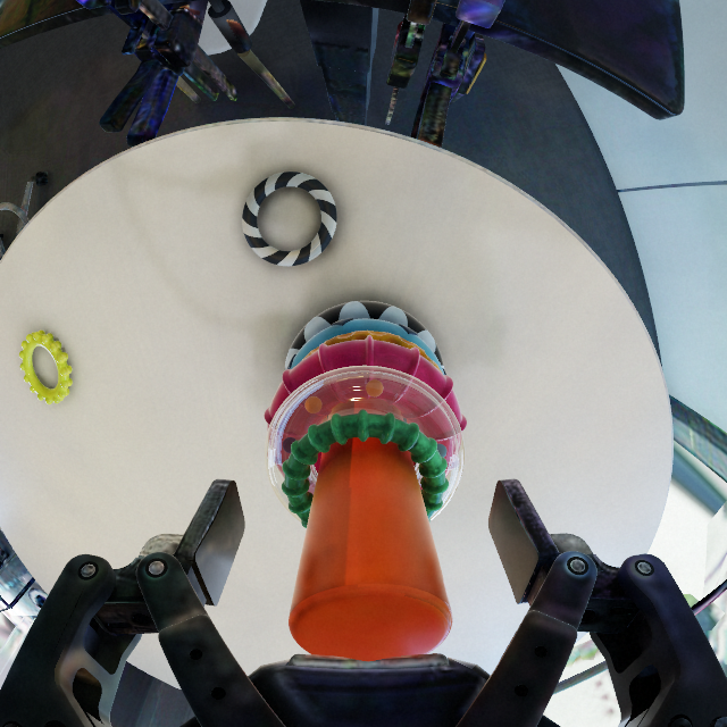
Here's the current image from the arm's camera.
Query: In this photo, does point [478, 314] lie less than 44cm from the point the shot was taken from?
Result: Yes.
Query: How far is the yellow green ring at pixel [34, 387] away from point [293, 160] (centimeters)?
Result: About 30.1cm.
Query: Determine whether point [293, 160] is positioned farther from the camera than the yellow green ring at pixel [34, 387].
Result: No.
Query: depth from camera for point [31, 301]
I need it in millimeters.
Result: About 237mm.
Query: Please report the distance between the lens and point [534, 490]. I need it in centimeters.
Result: About 29.2cm.
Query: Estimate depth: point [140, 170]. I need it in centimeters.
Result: About 20.9cm.
